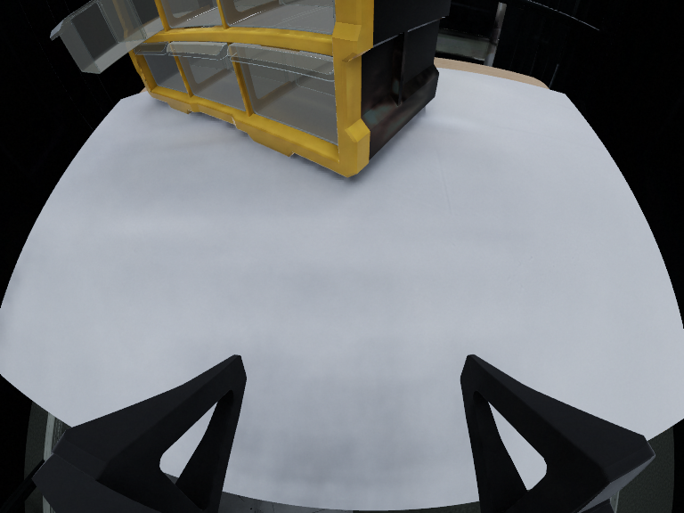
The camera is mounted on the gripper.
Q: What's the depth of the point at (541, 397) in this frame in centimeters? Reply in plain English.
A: I'd estimate 6.1cm.
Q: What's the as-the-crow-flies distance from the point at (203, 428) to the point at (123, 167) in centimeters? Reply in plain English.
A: Estimated: 30.8cm.
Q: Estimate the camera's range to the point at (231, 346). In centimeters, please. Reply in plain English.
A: 17.6cm, roughly.
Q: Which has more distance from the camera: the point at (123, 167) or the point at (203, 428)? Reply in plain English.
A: The point at (123, 167), by depth.
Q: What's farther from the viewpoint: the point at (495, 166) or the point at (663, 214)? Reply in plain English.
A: The point at (663, 214) is farther.
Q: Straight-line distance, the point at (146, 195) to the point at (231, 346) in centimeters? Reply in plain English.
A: It comes to 18.9cm.
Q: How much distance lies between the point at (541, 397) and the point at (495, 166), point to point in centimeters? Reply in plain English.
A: Looks like 24.4cm.
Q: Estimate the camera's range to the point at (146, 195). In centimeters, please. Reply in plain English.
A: Looks like 24.9cm.
